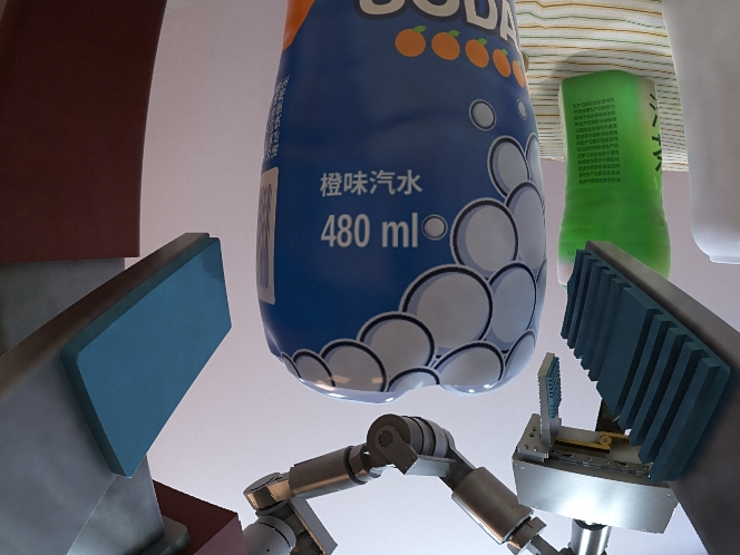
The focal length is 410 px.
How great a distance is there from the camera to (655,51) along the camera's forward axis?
0.457ft

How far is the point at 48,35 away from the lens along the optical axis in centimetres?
16.2

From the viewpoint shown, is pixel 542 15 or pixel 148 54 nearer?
pixel 542 15

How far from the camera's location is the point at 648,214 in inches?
6.77

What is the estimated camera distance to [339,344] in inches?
2.69

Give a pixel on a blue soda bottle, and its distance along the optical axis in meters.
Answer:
[388, 107], 0.063 meters

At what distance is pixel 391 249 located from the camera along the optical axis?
0.209 feet

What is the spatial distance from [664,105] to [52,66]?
15.07 inches

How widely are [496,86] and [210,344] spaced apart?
0.242ft

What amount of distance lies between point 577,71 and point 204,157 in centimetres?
114.7

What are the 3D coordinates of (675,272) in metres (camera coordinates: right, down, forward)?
(0.709, -0.005, 0.772)

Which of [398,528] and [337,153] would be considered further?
[398,528]

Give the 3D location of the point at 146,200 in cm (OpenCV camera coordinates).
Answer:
(-74.1, -24.9, 120.8)

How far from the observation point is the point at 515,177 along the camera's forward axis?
2.70 inches

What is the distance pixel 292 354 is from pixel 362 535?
1244 millimetres

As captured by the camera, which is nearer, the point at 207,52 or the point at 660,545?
the point at 660,545

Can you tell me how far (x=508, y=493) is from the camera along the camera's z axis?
16.94 inches

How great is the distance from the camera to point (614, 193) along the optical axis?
0.177 meters
